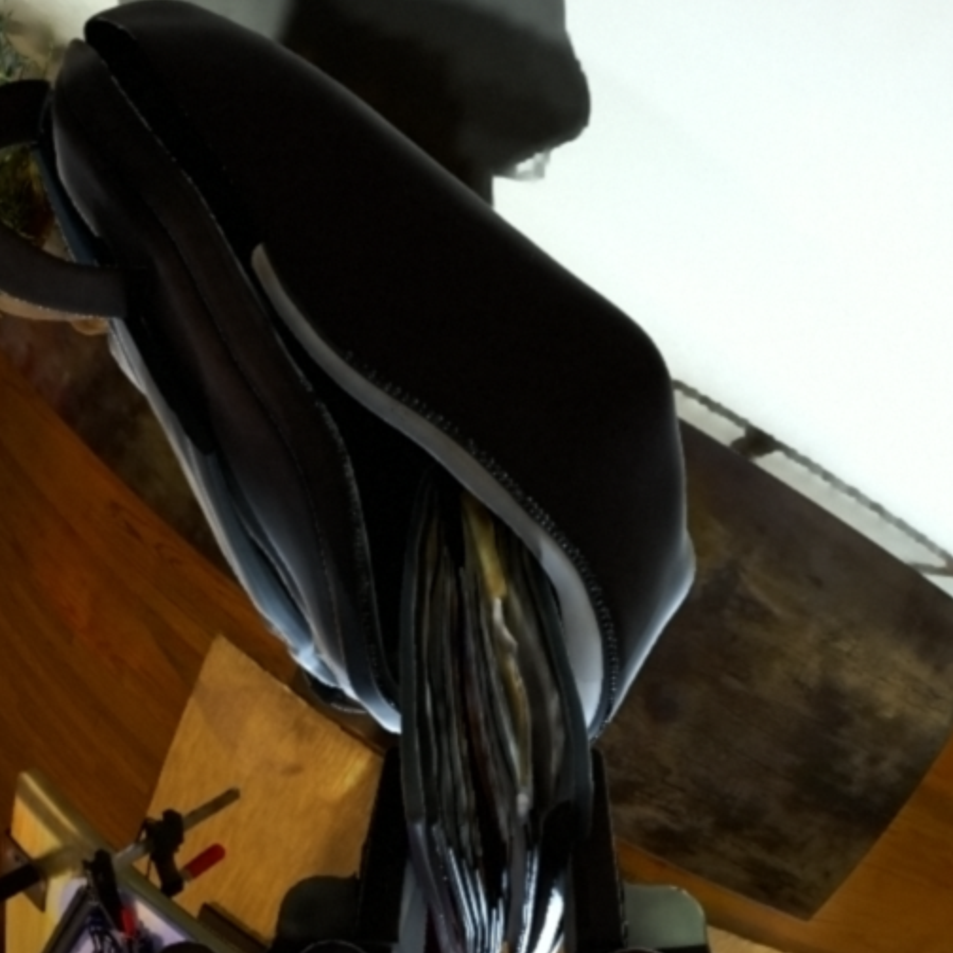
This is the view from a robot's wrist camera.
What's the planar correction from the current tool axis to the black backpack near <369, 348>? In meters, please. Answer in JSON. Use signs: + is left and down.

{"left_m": 0.025, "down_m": -0.066}

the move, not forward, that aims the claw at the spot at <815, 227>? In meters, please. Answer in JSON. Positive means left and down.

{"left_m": -0.112, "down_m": -0.092}

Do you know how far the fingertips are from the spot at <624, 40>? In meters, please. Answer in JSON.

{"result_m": 0.200}

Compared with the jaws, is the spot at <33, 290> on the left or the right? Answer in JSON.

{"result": "left"}

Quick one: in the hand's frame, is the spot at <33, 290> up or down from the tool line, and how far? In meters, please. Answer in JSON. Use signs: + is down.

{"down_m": -0.088}

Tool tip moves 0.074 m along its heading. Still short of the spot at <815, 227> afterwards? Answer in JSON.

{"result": true}

